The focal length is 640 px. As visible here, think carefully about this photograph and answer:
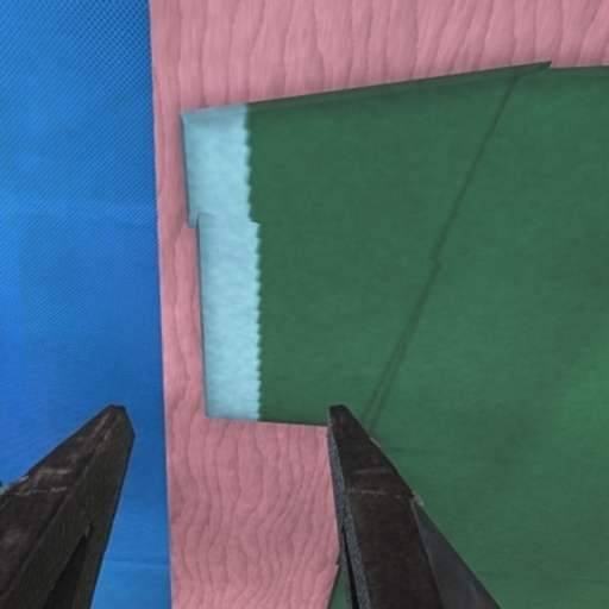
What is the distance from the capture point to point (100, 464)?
11.8 cm

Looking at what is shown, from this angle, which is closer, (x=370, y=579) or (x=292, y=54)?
(x=370, y=579)

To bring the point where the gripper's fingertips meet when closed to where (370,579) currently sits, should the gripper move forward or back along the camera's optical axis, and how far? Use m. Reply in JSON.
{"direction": "back", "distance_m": 0.044}

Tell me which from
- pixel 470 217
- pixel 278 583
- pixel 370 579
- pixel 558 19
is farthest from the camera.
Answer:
pixel 278 583

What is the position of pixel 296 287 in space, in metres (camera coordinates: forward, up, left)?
(0.160, 0.004, 0.002)

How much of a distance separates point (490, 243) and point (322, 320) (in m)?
0.047

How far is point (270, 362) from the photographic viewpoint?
17.7 cm

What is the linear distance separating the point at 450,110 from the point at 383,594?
9.3cm

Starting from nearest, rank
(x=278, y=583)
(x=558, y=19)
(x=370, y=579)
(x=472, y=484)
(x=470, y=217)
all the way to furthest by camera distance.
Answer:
1. (x=370, y=579)
2. (x=558, y=19)
3. (x=470, y=217)
4. (x=472, y=484)
5. (x=278, y=583)

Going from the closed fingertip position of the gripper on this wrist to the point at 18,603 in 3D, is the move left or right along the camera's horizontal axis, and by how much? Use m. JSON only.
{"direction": "left", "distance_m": 0.023}

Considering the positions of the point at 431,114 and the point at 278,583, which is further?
the point at 278,583

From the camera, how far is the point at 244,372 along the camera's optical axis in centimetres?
18.0

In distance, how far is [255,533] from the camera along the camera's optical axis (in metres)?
0.242

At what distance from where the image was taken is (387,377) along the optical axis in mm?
182

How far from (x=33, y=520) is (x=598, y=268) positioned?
0.136m

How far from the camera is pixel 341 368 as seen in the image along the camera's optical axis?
0.179 metres

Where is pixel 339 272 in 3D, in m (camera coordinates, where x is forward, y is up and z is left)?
(0.157, 0.008, -0.009)

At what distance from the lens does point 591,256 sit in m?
0.155

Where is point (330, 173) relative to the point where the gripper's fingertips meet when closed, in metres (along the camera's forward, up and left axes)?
(0.008, 0.051, -0.023)

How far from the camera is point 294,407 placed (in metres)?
0.189

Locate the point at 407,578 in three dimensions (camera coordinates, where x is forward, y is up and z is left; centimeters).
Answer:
(8.8, -3.8, -1.4)

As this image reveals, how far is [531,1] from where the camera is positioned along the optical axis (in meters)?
0.122

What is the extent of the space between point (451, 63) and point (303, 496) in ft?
0.509

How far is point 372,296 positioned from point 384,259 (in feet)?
0.039

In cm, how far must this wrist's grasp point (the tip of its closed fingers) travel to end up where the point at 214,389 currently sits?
5.3

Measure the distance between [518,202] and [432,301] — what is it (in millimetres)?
33

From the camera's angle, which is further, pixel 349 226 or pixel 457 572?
pixel 349 226
